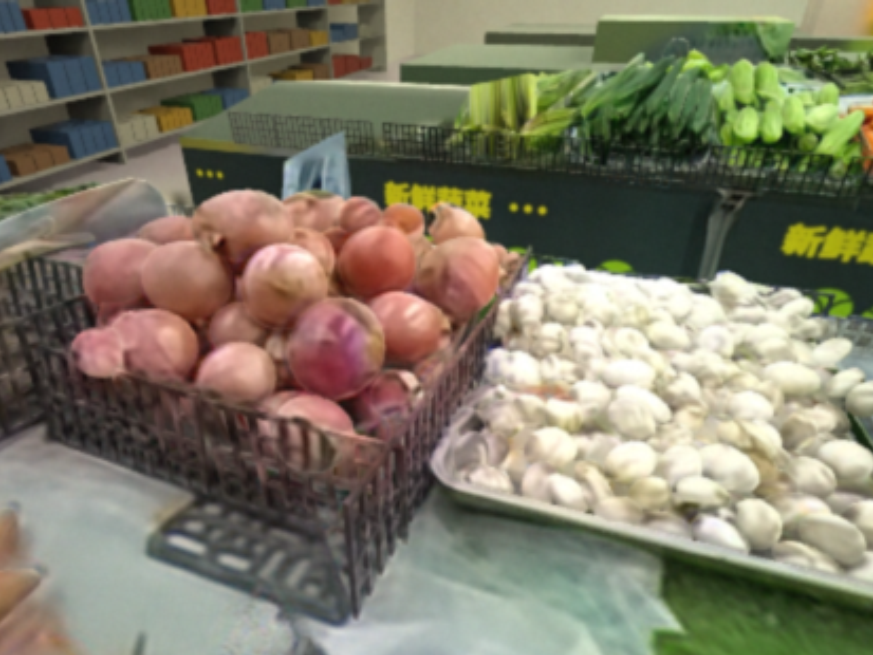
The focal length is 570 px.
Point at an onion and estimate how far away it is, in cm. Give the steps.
Location: (292, 286)
Opposite edges: (248, 312), (313, 255)
Apparent span = sqrt((313 - 248)^2 + (312 - 255)^2) = 86 px
True span ≈ 8.6 cm
Depth = focal length * true span / apparent span = 570 * 8.6 / 86 = 57.0 cm
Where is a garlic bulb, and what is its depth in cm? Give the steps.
Location: (757, 531)
Opposite edges: (758, 498), (758, 548)
Apparent span = 548 - 498 = 50 px
True span ≈ 3.9 cm
Depth = focal length * true span / apparent span = 570 * 3.9 / 50 = 44.5 cm
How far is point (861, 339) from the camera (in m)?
0.86
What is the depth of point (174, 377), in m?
0.54
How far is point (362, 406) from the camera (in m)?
0.55
